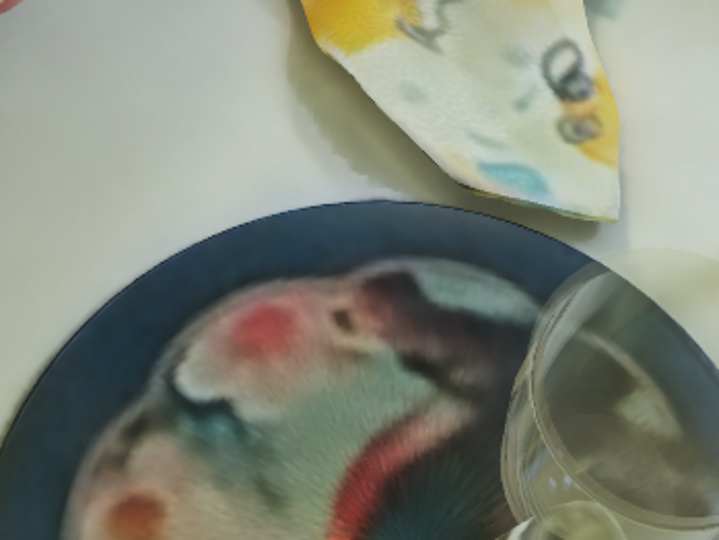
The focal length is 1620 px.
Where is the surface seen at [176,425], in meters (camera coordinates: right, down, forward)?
(-0.047, 0.040, 0.431)

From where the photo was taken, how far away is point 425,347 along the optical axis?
449 millimetres

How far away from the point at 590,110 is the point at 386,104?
0.07 meters

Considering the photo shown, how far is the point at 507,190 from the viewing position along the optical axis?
18.53 inches

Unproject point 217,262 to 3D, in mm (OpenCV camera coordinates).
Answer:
(-38, -2, 453)

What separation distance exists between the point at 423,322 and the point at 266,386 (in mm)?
47

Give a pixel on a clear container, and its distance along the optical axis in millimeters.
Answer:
(610, 483), 432 millimeters

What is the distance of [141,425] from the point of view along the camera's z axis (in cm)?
43.0

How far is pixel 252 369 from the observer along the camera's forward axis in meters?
0.44

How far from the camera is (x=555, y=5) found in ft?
1.65

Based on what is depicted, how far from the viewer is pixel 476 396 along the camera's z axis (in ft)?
1.46

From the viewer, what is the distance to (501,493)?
1.420ft

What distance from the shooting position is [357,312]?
0.45 m

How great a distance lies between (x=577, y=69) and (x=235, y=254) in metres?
0.12
